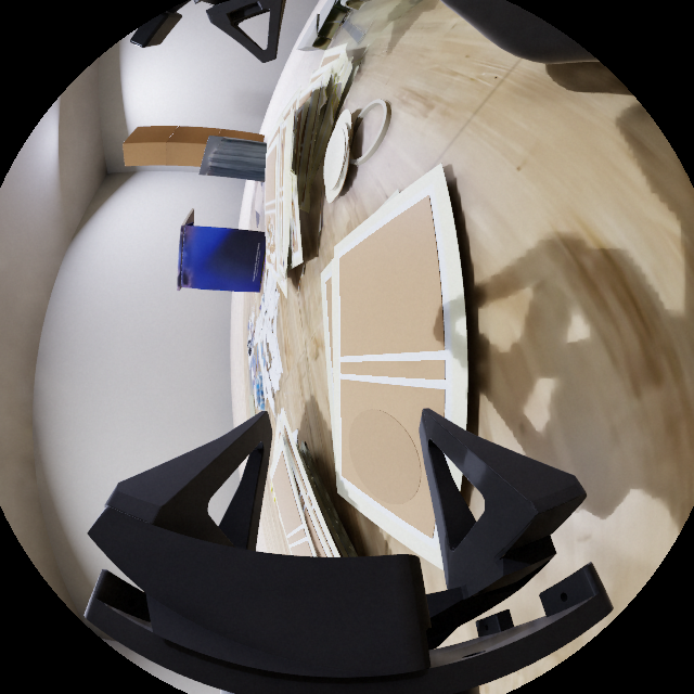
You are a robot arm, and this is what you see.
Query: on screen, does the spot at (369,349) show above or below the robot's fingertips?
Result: In the frame, the spot at (369,349) is above the robot's fingertips.
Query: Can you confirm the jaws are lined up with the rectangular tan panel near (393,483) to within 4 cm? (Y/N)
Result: N
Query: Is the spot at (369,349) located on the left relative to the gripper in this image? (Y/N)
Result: N
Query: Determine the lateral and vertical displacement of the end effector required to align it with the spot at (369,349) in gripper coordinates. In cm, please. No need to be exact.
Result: Move 2 cm right and 1 cm down.
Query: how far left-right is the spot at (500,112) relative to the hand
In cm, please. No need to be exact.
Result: Approximately 9 cm right.
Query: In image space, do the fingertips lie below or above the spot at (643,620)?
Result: The fingertips appear above the spot at (643,620) in the image.
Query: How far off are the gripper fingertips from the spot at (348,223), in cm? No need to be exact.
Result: Around 23 cm to the spot at (348,223).
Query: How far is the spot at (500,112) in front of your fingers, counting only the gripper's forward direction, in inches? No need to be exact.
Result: 2 in.
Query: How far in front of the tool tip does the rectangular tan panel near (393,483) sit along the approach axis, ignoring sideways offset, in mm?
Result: 24 mm.
